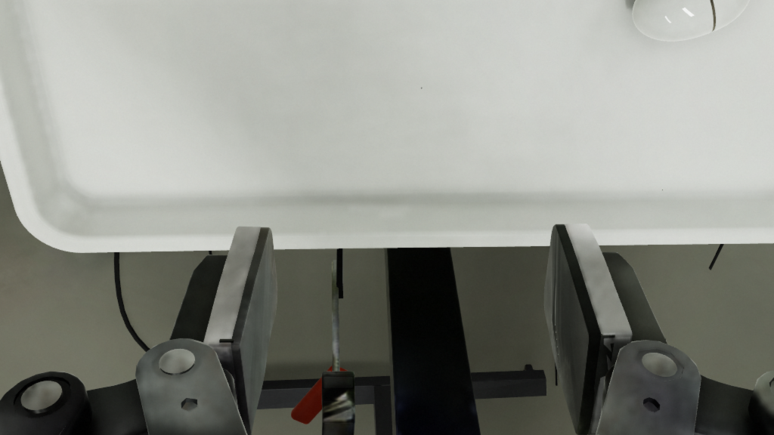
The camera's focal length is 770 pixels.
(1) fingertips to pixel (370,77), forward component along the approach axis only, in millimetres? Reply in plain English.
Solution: About 272 mm, forward only.
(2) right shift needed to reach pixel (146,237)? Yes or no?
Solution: no
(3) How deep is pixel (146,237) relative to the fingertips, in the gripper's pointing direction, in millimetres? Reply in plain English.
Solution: 243 mm in the pointing direction.
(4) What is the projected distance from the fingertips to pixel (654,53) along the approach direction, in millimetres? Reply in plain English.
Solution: Something like 279 mm.
